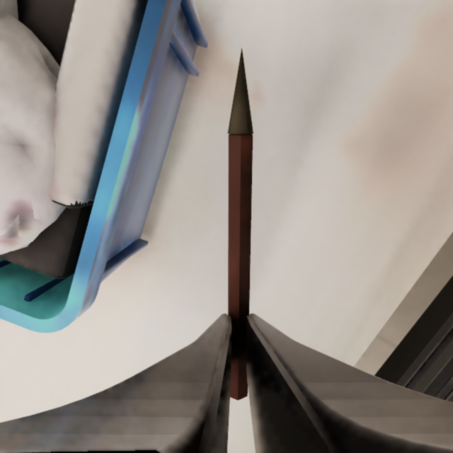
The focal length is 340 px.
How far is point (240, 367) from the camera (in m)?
0.101
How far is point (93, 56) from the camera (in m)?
0.117
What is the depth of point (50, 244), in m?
0.148
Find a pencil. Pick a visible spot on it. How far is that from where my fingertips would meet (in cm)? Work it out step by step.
Where the fingertips would meet: at (236, 325), depth ≈ 10.4 cm
Pencil: at (241, 207), depth ≈ 8.9 cm
Ahead = object depth - fingertip depth = 8.9 - 10.4 = -1.5 cm
Right of the fingertips ≈ 0.1 cm
Down from the fingertips ≈ -3.5 cm
Distance = √(ahead² + right² + down²) = √((-1.5)² + 0.1² + (-3.5)²) = 3.8 cm
